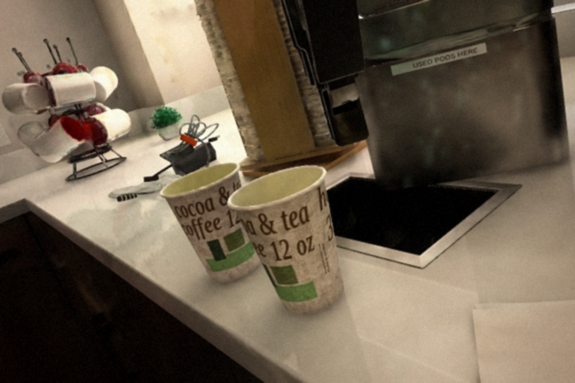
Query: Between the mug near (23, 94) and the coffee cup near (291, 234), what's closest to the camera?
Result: the coffee cup
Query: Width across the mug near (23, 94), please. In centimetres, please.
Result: 8.5cm
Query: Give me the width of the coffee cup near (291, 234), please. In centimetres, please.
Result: 7.0cm
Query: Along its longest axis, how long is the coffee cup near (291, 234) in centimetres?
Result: 13.2cm
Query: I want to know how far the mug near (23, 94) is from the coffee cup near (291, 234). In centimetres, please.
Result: 117.5cm
